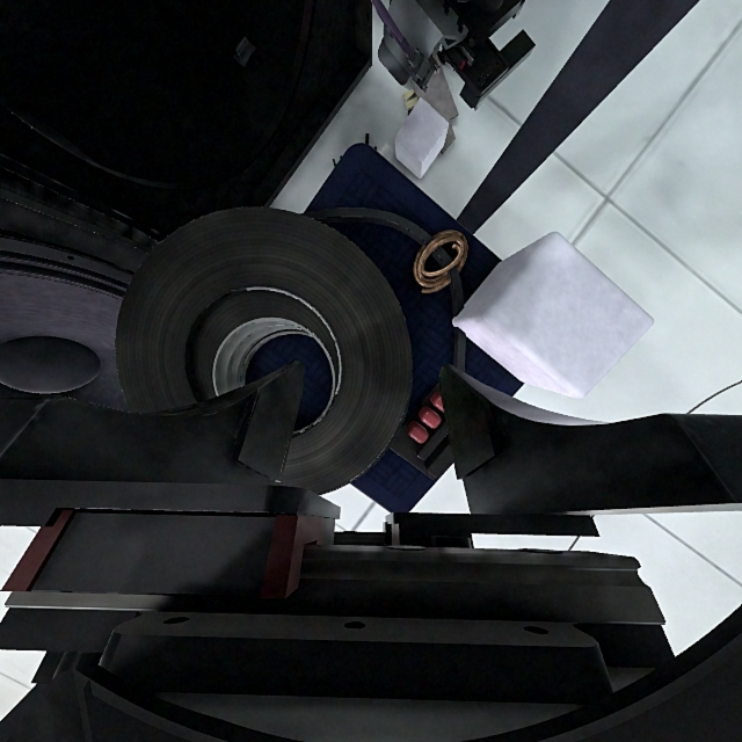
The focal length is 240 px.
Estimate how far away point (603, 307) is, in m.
0.147
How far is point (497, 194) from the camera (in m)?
0.336
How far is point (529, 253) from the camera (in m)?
0.151
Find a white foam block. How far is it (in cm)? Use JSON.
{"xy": [530, 302], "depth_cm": 14.7}
